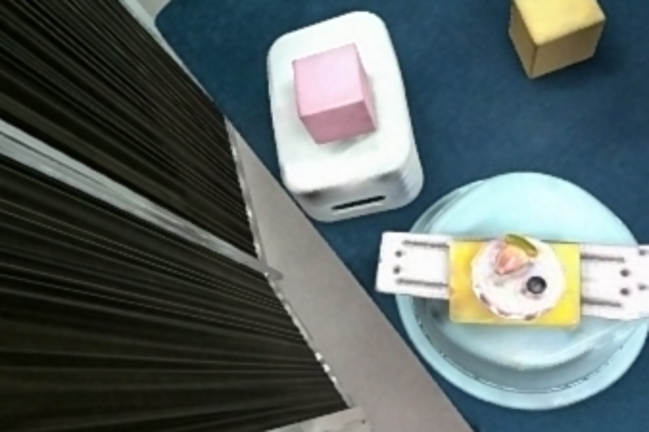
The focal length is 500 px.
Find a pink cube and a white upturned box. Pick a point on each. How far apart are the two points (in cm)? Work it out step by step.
Pink cube: pixel (336, 83), depth: about 50.6 cm
White upturned box: pixel (352, 160), depth: about 55.6 cm
Difference in the image plane: about 7.4 cm
Depth difference = 55.6 - 50.6 = 5.0 cm
Total distance = sqrt(difference in the image plane^2 + depth difference^2) = sqrt(7.4^2 + 5.0^2) = 8.9 cm
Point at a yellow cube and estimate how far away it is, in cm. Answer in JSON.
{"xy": [571, 27], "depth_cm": 53.5}
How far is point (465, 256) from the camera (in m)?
0.455
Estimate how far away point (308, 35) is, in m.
0.620
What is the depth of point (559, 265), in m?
0.395
